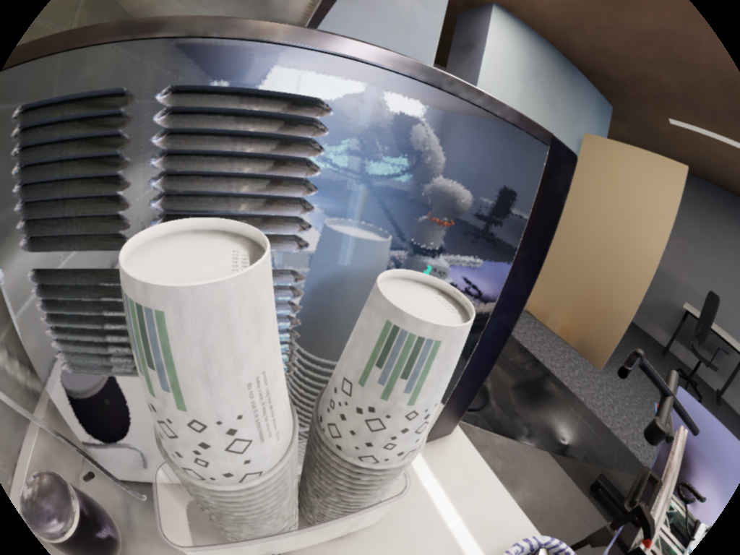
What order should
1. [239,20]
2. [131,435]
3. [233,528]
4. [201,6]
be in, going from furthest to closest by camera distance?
[201,6] > [131,435] > [233,528] > [239,20]

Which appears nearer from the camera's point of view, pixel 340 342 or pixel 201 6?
pixel 340 342

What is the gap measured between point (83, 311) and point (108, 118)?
0.13 m

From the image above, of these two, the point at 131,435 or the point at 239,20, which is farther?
the point at 131,435

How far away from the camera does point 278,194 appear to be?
0.511 feet

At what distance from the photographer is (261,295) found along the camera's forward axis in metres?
0.10

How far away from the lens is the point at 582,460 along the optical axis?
1211 millimetres

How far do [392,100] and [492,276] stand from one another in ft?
0.60

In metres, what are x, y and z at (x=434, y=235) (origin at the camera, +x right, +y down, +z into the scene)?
(0.048, -0.031, 0.212)

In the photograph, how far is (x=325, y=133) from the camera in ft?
0.49

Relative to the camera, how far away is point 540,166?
0.22 metres

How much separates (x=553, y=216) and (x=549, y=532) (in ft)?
5.06

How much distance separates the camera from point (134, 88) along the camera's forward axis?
0.303 ft

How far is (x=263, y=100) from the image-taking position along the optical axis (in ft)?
0.42

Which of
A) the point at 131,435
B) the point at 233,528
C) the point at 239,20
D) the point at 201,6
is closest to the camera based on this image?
the point at 239,20

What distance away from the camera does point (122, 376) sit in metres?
0.16

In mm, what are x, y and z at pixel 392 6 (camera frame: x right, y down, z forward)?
(52, -616, 457)

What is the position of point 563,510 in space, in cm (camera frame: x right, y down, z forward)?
(99.3, 119.8, 91.8)

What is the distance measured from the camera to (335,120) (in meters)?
0.15

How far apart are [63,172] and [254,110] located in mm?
122

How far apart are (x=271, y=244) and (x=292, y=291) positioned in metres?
0.04

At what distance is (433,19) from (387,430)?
0.81 metres

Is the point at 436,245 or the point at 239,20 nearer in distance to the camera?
the point at 239,20
